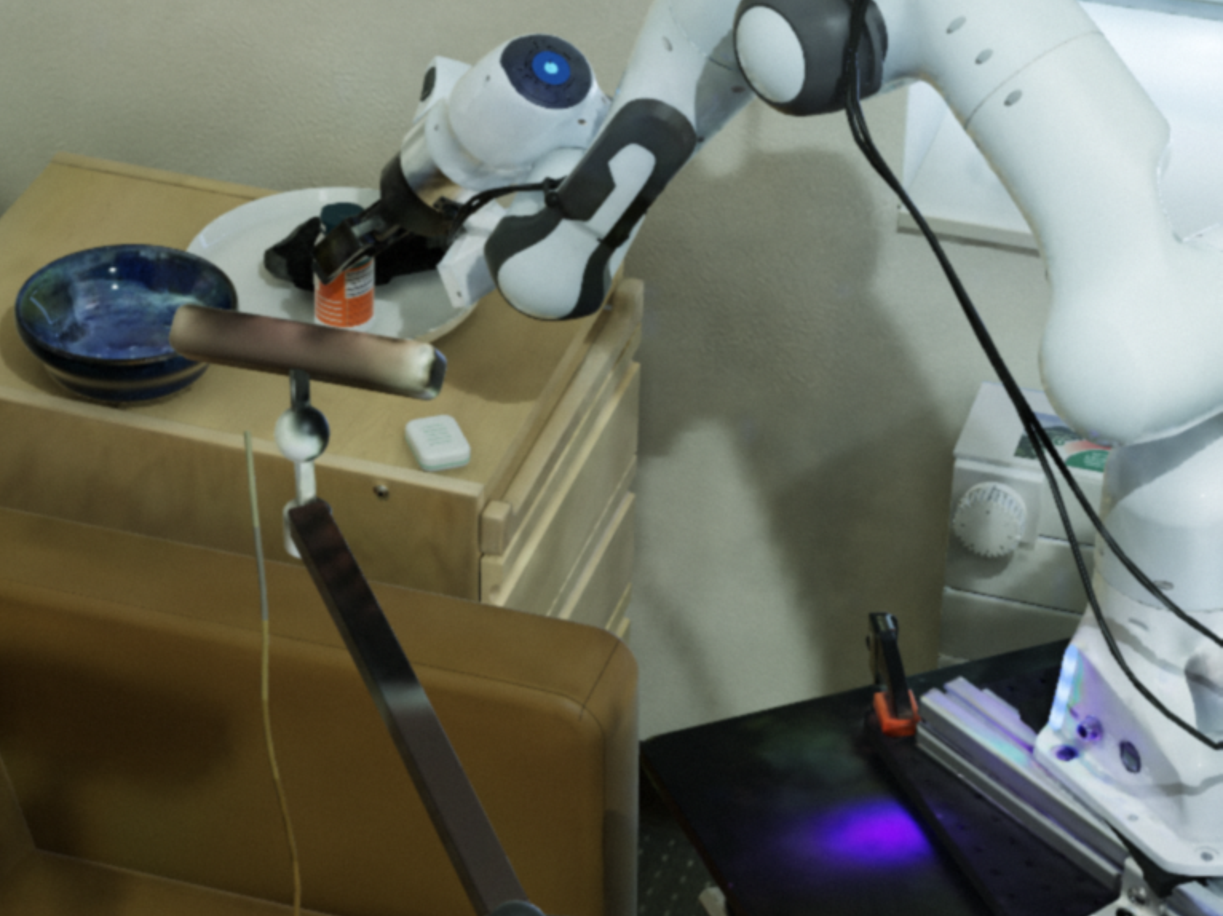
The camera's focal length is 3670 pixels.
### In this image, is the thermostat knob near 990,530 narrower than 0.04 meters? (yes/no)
No.

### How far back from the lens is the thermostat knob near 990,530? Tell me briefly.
It's 3.14 meters away.

